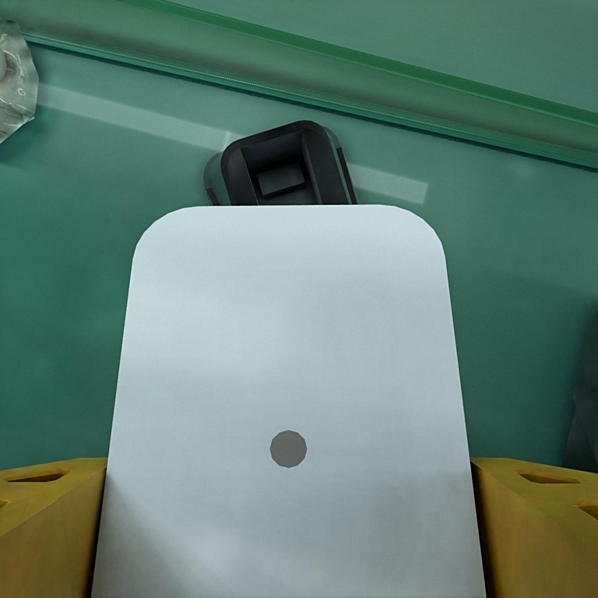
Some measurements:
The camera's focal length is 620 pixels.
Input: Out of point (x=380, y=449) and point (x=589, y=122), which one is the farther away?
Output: Point (x=589, y=122) is further.
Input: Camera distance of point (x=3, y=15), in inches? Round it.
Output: Estimated at 8in.
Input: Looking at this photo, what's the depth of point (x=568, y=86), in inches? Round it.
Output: 8in from the camera.
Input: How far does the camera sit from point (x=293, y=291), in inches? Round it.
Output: I'd estimate 3in.
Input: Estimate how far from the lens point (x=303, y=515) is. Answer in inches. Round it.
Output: 3in.
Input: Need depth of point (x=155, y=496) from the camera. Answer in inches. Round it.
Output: 3in or so.
